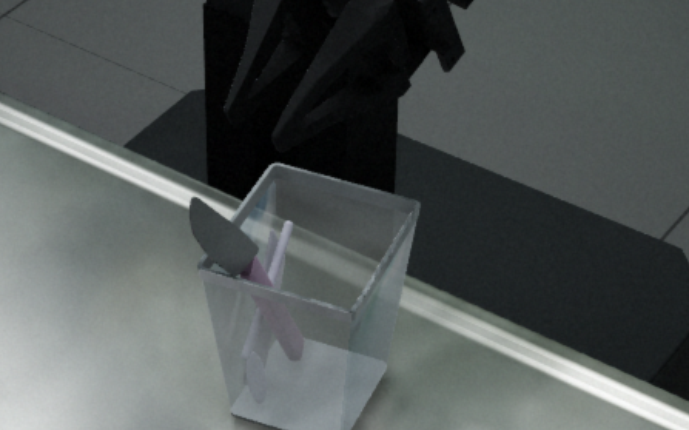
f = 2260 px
[request] What distance separates the paring knife seen at 228,247 from the camera, in m? A rough figure will do.
[reply] 1.1m from the camera.
[request] What distance separates the slender pale rod seen at 279,248 from the camera, in m? A rough figure will do.
[reply] 1.2m from the camera.
[request] What distance separates the translucent cutlery holder seen at 290,379 from the camera, in m? A rough figure will do.
[reply] 1.2m from the camera.
[request] What distance separates the spot at 43,42 from the camera, in m? A rough figure will do.
[reply] 2.9m from the camera.
[request] What distance separates the spot at 429,198 from the camera, in m? A rough figure will do.
[reply] 2.2m from the camera.
[request] What distance separates the spot at 0,292 from the camera, in m? A rough figure will do.
[reply] 1.3m from the camera.
[request] What's the depth of the spot at 222,25 in this frame, in m? A rough figure will do.
[reply] Roughly 1.9m from the viewpoint.
